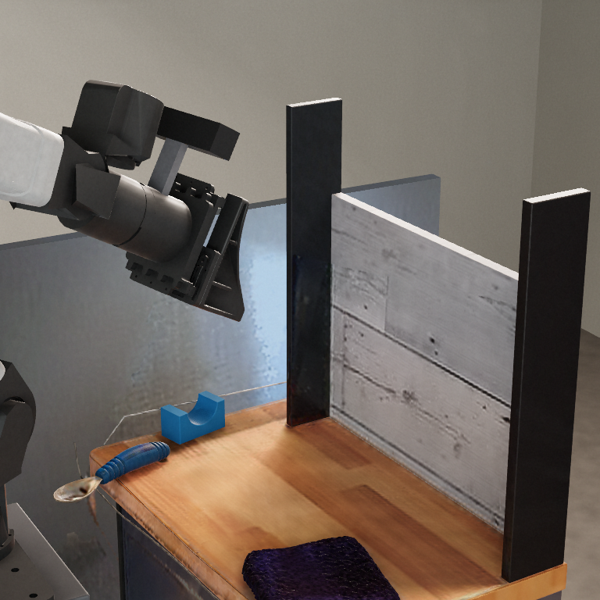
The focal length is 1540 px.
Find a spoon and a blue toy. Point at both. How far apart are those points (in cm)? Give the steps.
Spoon: pixel (80, 491), depth ≈ 142.1 cm
Blue toy: pixel (198, 424), depth ≈ 152.0 cm
Gap in the image plane ≈ 11.6 cm
Depth gap = 152.0 - 142.1 = 9.9 cm
Straight-line distance = √(gap in the image plane² + depth gap²) = √(11.6² + 9.9²) = 15.3 cm
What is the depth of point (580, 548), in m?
2.77
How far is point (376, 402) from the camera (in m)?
1.48
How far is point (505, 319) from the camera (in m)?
1.28
